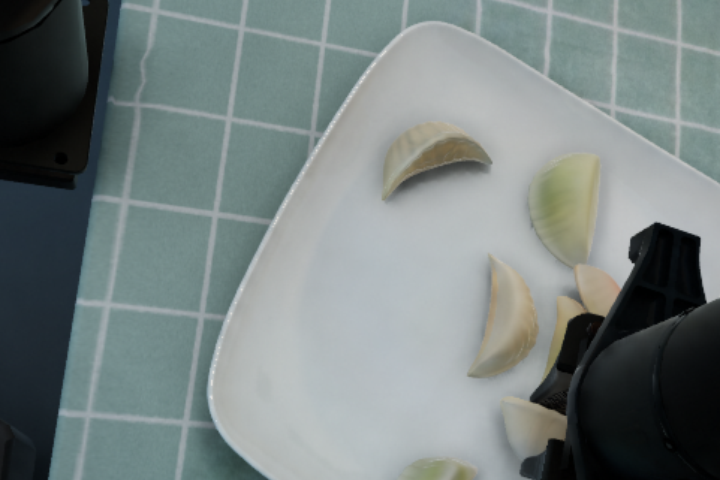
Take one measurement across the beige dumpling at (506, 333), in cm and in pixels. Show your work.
Actual size: about 4.7 cm
Endpoints: (499, 373), (517, 272)
Size in pixels = sqrt((517 - 499)^2 + (373 - 272)^2) = 103 px
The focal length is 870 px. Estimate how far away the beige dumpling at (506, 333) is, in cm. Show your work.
Distance from the camera = focal length * actual size / size in pixels = 870 * 4.7 / 103 = 39.7 cm
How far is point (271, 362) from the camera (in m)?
0.37
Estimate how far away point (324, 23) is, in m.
0.42
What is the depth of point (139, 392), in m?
0.36
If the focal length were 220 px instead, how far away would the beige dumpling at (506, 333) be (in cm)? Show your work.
Distance from the camera = focal length * actual size / size in pixels = 220 * 4.7 / 103 = 10.0 cm
